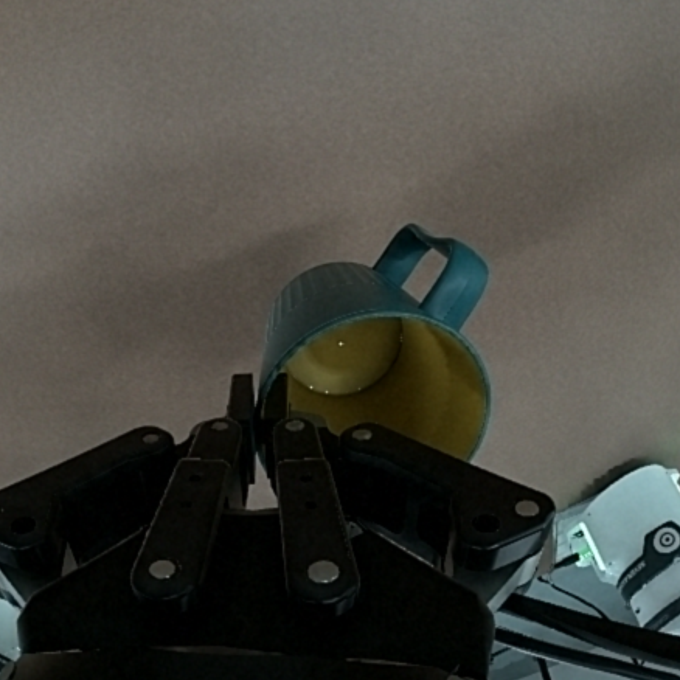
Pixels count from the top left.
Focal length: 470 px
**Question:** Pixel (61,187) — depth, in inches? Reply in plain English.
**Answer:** Pixel (61,187) sits 11.5 inches from the camera.

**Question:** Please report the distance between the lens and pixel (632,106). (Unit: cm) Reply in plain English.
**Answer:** From where the picture was taken, pixel (632,106) is about 30.5 centimetres away.

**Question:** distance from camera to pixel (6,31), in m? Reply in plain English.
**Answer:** The estimated depth of pixel (6,31) from the camera is 0.221 metres.

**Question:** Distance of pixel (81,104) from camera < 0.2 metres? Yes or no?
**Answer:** no

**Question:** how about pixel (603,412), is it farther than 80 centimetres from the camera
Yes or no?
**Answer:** no

